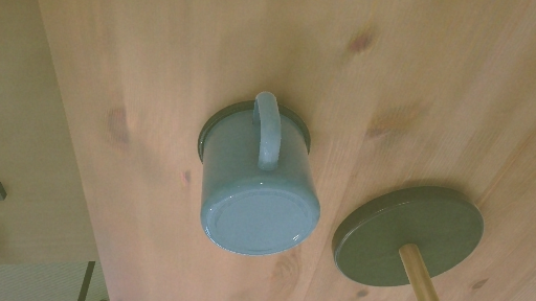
Side to side, the width of the blue mug at (235, 156) is about 7 cm.
Along its longest axis, the blue mug at (235, 156) measures 11 cm.
The distance of the blue mug at (235, 156) from the mug tree at (407, 252) is about 24 cm.
